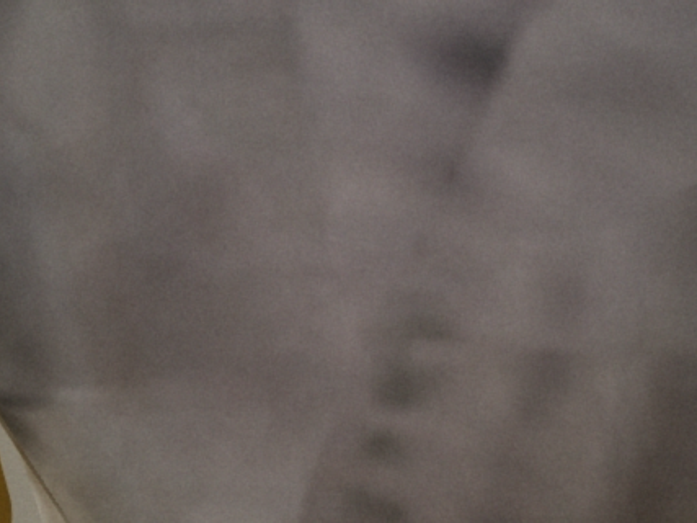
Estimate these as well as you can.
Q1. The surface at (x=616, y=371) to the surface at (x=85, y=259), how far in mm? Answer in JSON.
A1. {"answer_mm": 42}

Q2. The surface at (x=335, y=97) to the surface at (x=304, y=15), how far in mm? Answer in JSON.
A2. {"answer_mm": 6}

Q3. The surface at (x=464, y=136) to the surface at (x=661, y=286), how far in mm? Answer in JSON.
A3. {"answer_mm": 18}

